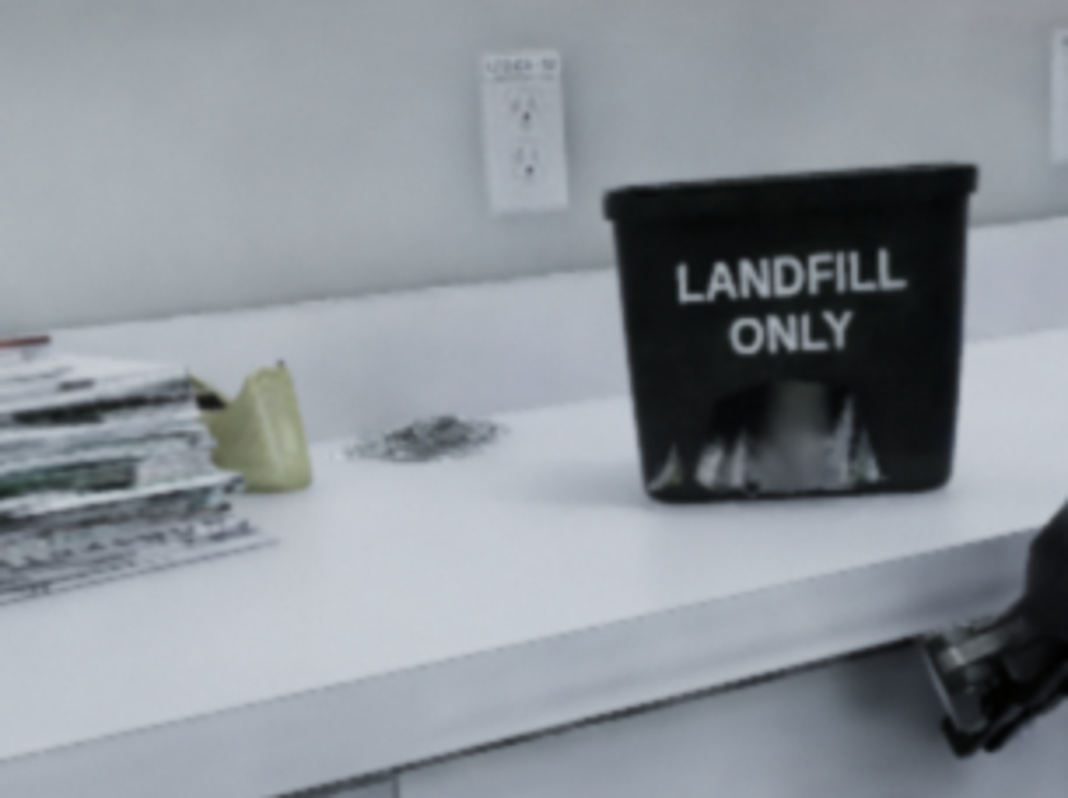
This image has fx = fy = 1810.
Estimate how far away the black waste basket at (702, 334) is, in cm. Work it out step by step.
True size ≈ 17.0 cm
Opposite edges: (627, 349), (962, 325)
Size in the image = √((962 − 627)² + (349 − 325)²) = 336 px
Distance from the camera = focal length × true size / size in the image = 1810 × 17.0 / 336 = 91.6 cm
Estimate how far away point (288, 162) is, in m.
1.284
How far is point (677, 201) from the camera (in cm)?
90.6
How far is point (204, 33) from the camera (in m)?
1.235
